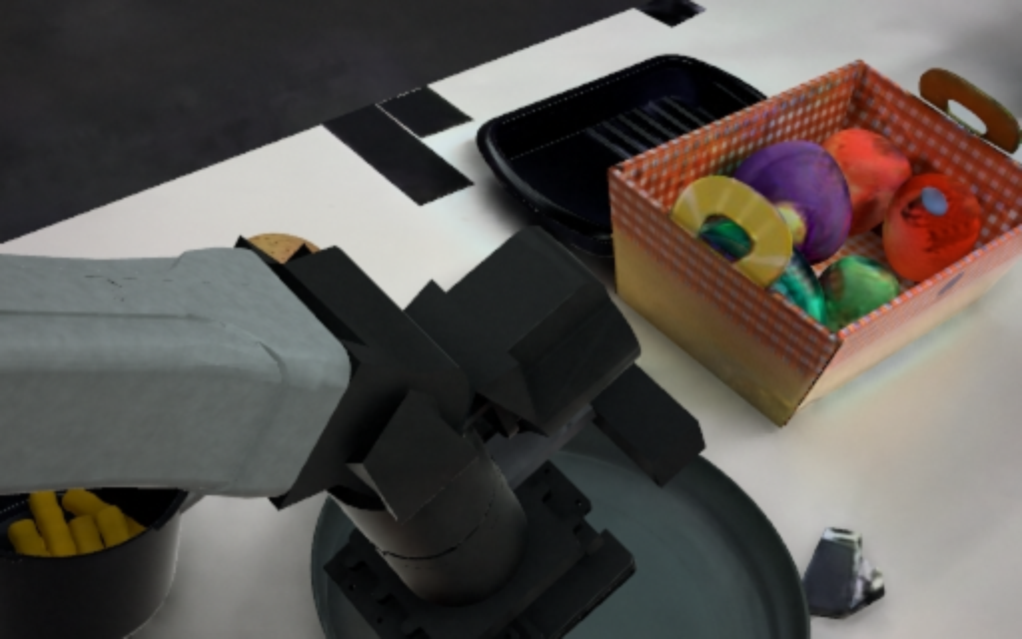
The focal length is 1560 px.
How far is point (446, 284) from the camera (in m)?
0.98
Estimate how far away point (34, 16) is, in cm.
246.2
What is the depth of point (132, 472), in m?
0.43
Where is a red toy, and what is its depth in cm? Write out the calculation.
Pixel: (939, 216)
Edges: (884, 248), (975, 196)
Apparent size = √((975 − 884)² + (248 − 196)²) = 105 px
True size ≈ 6.9 cm
Distance = focal length × true size / apparent size = 1560 × 6.9 / 105 = 102.5 cm
